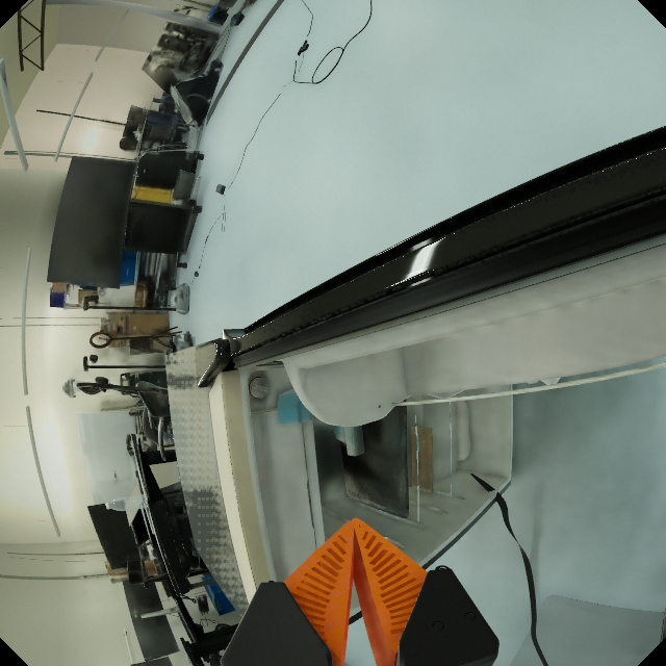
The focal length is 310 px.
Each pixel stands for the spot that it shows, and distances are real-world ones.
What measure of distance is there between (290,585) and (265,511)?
37.3 centimetres

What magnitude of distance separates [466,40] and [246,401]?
1.49m

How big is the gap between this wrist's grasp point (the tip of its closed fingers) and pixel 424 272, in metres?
0.11

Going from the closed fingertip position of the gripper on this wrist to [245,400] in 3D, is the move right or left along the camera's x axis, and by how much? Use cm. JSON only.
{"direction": "left", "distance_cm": 9.6}

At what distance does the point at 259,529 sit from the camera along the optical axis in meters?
0.29

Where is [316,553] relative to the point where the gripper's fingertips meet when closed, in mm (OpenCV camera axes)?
(-12, -13, -16)

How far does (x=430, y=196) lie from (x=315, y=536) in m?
1.09

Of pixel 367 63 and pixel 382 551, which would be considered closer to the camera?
pixel 382 551

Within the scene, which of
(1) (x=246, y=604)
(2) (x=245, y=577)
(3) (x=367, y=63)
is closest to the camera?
(2) (x=245, y=577)

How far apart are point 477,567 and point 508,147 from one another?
1.46m

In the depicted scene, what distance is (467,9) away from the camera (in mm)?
725

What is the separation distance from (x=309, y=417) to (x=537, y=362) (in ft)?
1.04

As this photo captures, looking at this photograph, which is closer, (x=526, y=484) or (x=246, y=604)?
(x=246, y=604)

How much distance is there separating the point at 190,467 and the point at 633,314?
0.60m

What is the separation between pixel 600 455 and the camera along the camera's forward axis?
575 mm

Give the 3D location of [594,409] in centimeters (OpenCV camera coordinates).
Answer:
(70.1, 20.5, 60.7)

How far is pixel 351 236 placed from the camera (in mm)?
1359

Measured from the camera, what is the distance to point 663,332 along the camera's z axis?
0.447 ft

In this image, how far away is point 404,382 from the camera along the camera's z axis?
0.34 meters

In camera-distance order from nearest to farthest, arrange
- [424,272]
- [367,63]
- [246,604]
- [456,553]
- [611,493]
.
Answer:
[424,272], [246,604], [611,493], [456,553], [367,63]

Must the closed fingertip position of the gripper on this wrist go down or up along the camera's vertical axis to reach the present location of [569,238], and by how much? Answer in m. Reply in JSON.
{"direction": "up", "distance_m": 0.108}

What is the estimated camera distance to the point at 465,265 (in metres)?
0.10

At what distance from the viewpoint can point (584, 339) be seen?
190mm

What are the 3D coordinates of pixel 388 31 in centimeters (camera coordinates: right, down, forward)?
(29.6, -160.1, 107.9)

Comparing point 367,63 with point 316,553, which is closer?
point 316,553

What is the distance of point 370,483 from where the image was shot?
2.352 ft

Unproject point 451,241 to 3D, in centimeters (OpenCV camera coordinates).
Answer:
(4.2, -3.3, 10.3)
